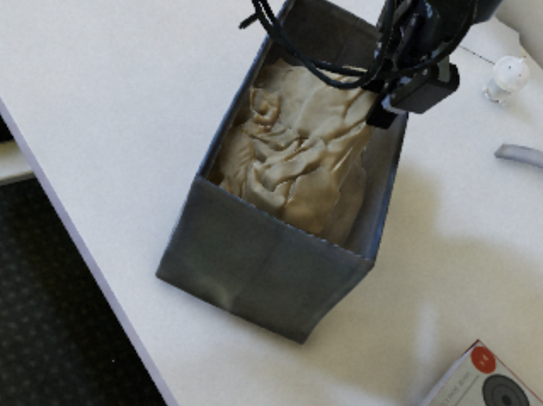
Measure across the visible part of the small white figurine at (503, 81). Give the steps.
Physical span ≈ 6.8 cm
Edge pixels: (487, 98), (524, 61)
Apparent span = √((524 - 487)² + (98 - 61)²) = 52 px
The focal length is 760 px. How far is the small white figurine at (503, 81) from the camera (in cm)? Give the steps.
Distance from the camera = focal length × physical span / apparent span = 760 × 6.8 / 52 = 99.4 cm
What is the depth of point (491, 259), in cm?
81.4
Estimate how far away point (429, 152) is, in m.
0.879
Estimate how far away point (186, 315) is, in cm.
61.9
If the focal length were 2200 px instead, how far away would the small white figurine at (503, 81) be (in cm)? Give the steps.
Distance from the camera = focal length × physical span / apparent span = 2200 × 6.8 / 52 = 287.7 cm
